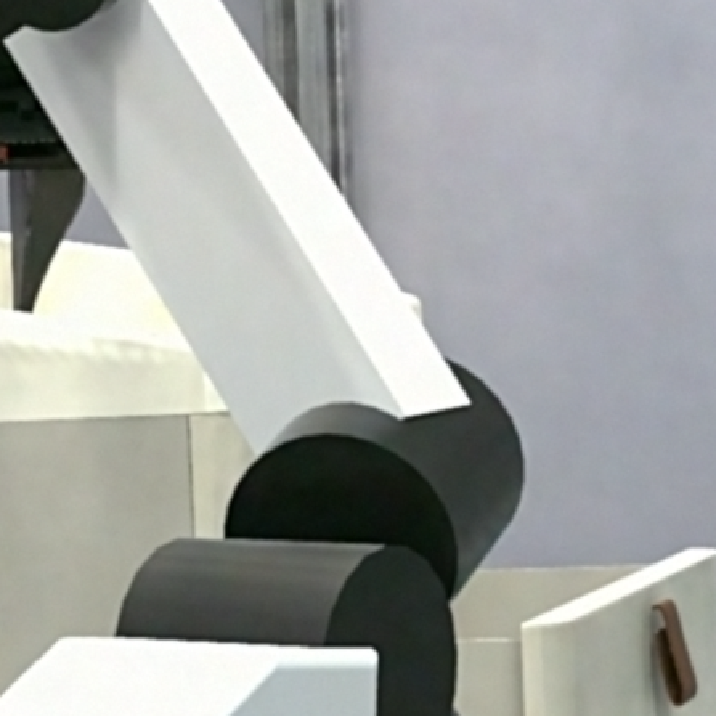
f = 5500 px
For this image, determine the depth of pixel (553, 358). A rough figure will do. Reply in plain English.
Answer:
Pixel (553, 358) lies at roughly 8 feet from the camera.
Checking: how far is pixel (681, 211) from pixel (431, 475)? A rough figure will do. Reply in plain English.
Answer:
Measured point to point, pixel (681, 211) and pixel (431, 475) are 5 feet apart.
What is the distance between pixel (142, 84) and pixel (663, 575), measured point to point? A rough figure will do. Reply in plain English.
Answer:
Straight-line distance, pixel (142, 84) to pixel (663, 575): 4 feet.
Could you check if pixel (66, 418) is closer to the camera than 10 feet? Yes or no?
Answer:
Yes.
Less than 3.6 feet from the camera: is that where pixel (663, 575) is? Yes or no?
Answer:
No.
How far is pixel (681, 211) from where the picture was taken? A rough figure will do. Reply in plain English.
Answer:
From the lens, pixel (681, 211) is about 8 feet away.
